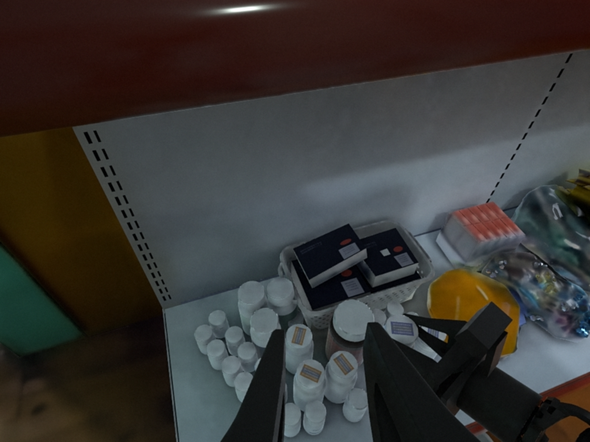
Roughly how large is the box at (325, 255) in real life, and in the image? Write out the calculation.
True span: about 10.8 cm
Edges: (302, 268), (359, 238)
Span in pixels = sqrt((359 - 302)^2 + (268 - 238)^2) = 64 px
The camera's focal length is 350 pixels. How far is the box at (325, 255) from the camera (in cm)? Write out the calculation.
Distance = focal length * true span / span in pixels = 350 * 10.8 / 64 = 59.1 cm
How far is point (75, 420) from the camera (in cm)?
66.4
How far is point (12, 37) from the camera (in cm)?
7.0
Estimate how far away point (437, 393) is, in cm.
37.2
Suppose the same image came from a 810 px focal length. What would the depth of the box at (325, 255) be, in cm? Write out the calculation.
Distance = focal length * true span / span in pixels = 810 * 10.8 / 64 = 136.7 cm
